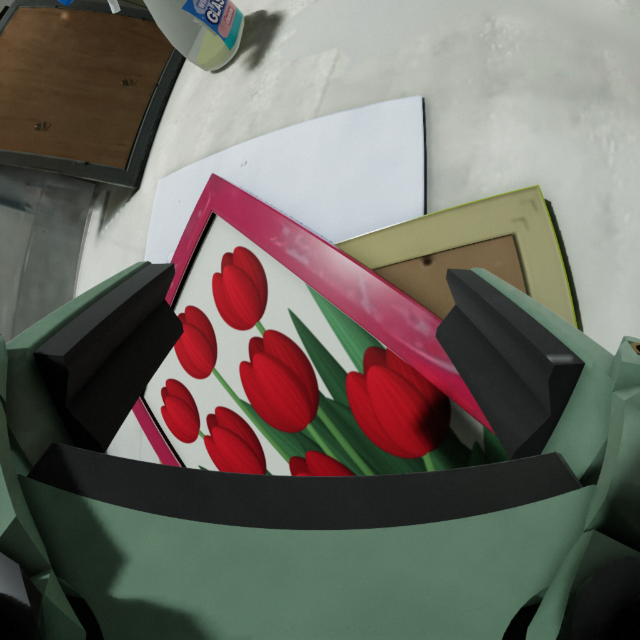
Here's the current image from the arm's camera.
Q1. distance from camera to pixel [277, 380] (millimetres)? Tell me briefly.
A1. Looking through the camera, pixel [277, 380] is about 201 millimetres away.

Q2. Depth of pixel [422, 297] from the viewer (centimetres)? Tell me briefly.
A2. Pixel [422, 297] is at a depth of 16 centimetres.

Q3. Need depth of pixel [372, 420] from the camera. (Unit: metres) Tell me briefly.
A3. The estimated depth of pixel [372, 420] from the camera is 0.17 metres.

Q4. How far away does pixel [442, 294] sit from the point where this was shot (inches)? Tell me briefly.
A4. Pixel [442, 294] lies at roughly 6 inches from the camera.

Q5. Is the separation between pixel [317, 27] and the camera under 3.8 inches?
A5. nope

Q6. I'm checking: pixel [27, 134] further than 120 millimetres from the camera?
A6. yep

